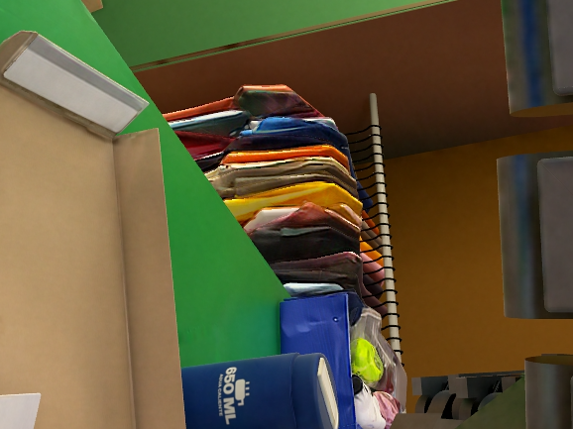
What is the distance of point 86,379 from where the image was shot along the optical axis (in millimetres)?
651

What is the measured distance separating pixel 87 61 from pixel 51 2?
0.064m

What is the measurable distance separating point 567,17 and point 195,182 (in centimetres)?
83.6

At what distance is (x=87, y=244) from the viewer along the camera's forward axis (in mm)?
687

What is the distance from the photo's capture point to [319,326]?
1169 millimetres

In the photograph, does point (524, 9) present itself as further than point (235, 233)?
No

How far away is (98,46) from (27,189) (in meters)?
0.209

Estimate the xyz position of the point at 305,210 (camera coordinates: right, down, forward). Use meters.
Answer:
(0.047, -0.010, 2.104)

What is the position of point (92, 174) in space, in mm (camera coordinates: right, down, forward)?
(-160, -33, 715)

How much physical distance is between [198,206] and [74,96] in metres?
0.303

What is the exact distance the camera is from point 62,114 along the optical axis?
68.3 cm

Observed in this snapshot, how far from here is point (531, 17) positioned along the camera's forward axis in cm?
14.2

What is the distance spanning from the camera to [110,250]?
0.723 meters

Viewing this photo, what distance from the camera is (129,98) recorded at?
2.387 ft

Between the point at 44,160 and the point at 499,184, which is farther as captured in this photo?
the point at 44,160

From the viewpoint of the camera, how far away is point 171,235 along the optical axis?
866 mm
